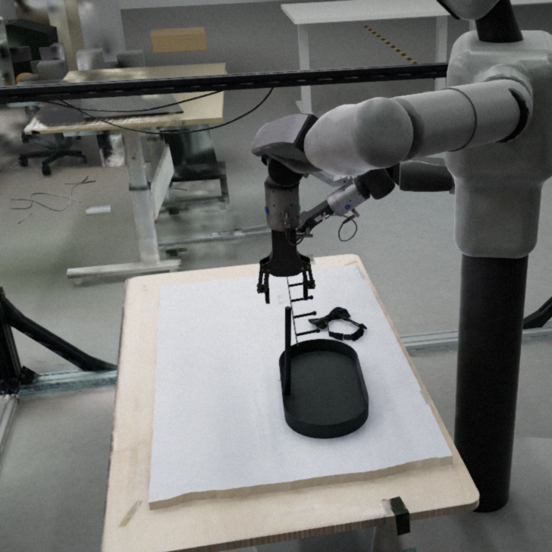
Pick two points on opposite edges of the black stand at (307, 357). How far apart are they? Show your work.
Actual size ≈ 15.6 cm
Edges: (279, 360), (356, 353)
Size in pixels = √((356 − 279)² + (360 − 353)²) = 77 px
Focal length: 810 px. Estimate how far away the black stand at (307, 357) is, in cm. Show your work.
Distance = focal length × actual size ÷ size in pixels = 810 × 15.6 ÷ 77 = 164.1 cm
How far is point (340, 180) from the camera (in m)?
1.82
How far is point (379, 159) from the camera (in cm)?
100.9
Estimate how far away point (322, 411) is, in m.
1.50
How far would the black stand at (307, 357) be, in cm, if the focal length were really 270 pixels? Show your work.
Distance = focal length × actual size ÷ size in pixels = 270 × 15.6 ÷ 77 = 54.7 cm
